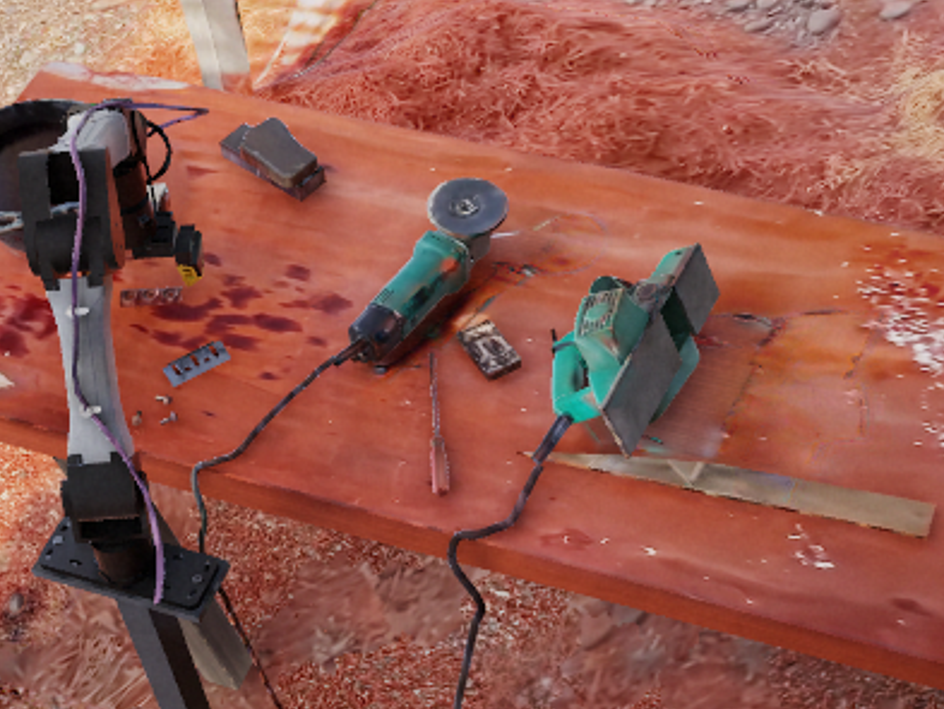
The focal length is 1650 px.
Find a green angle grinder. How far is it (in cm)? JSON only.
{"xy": [467, 236], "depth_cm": 204.8}
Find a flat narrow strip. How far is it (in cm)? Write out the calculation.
Pixel: (668, 474)
Endpoints: (592, 454), (931, 522)
Apparent size = √((931 - 592)² + (522 - 454)²) = 346 px
Actual size ≈ 39.1 cm
Depth = focal length × actual size / apparent size = 1650 × 39.1 / 346 = 186.5 cm
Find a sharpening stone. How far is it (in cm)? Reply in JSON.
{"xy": [265, 150], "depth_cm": 221.3}
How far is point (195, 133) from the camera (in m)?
2.312
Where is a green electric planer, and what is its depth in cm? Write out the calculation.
Pixel: (659, 316)
Endpoints: (536, 463), (701, 248)
Apparent size = √((701 - 536)² + (463 - 248)²) = 271 px
Actual size ≈ 33.0 cm
Depth = focal length × actual size / apparent size = 1650 × 33.0 / 271 = 200.9 cm
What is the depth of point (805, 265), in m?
2.099
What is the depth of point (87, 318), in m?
1.717
